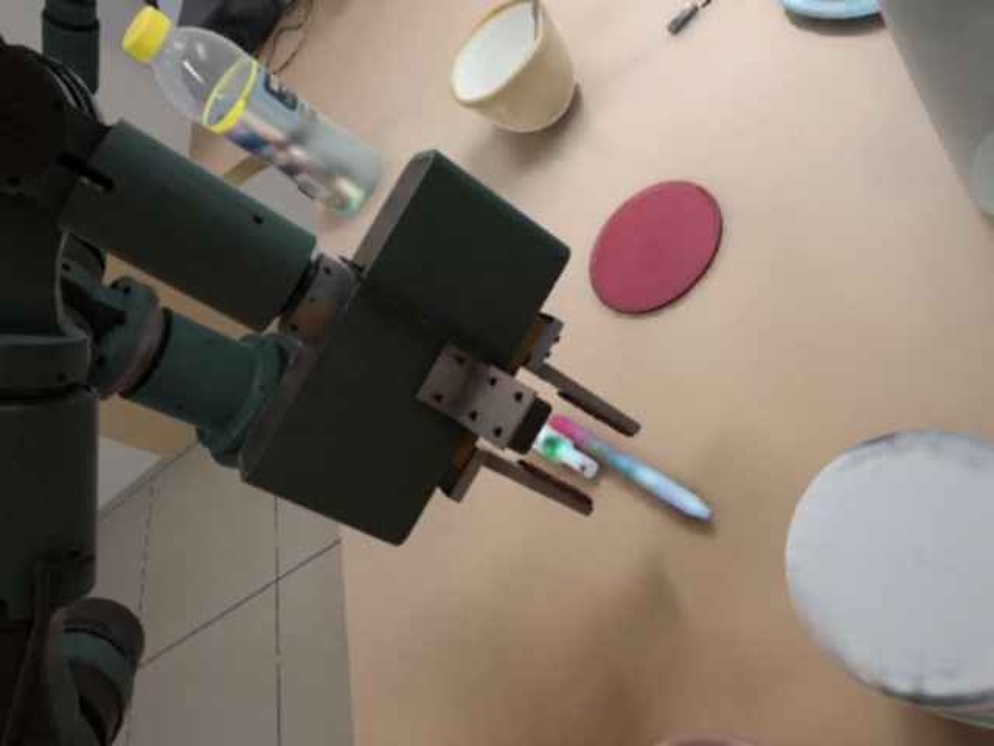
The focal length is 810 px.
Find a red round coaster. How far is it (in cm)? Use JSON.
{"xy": [636, 278], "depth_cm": 50.4}
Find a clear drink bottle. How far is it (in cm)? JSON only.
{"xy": [247, 101], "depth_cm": 66.5}
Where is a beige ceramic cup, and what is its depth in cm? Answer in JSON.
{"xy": [507, 55], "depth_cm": 63.4}
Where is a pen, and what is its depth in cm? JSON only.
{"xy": [657, 482], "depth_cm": 42.8}
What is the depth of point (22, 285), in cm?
32.2
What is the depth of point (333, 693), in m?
1.614
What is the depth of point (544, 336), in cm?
35.2
